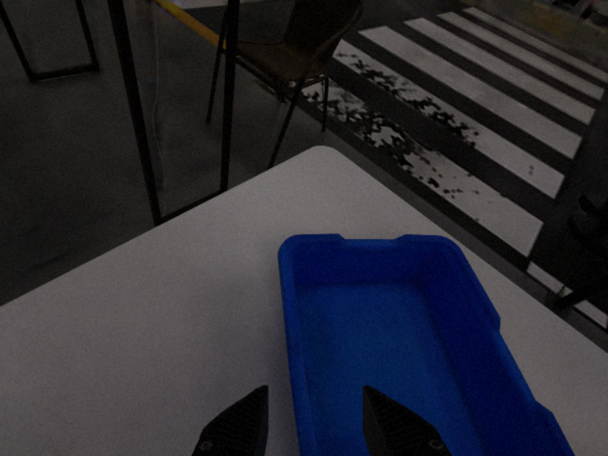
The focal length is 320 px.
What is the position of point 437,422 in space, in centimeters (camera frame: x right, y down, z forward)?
(14.3, 20.8, 34.0)

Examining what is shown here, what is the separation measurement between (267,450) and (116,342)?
18.1cm

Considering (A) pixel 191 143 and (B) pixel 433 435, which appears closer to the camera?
(B) pixel 433 435

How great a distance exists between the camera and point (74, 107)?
1592 mm

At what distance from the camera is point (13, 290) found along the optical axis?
3.327 ft

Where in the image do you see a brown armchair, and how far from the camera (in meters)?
(285,60), 1.550 meters

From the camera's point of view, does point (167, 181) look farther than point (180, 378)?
Yes

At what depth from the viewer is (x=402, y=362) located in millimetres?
372

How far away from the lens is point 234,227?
0.438m

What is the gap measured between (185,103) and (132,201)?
2.567 ft

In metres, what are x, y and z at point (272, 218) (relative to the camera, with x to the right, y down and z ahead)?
(-0.046, -0.015, 0.465)

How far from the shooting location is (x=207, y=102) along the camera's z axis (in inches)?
73.78

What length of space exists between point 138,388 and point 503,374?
0.364 m

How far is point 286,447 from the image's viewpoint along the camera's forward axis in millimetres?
297

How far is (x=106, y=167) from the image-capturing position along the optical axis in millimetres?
1405

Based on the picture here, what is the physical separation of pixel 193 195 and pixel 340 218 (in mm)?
1085

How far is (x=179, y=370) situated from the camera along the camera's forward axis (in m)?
0.315

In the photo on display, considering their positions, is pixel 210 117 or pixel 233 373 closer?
pixel 233 373
